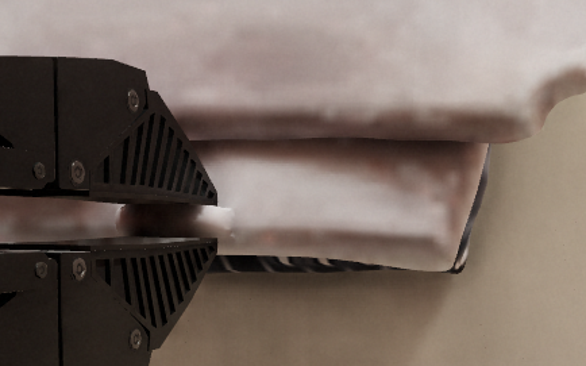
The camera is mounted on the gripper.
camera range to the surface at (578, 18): 18.4 cm
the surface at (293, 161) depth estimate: 21.2 cm
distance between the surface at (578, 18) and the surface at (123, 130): 12.1 cm
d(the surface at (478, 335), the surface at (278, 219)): 10.1 cm
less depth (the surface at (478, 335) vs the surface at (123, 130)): the surface at (123, 130)
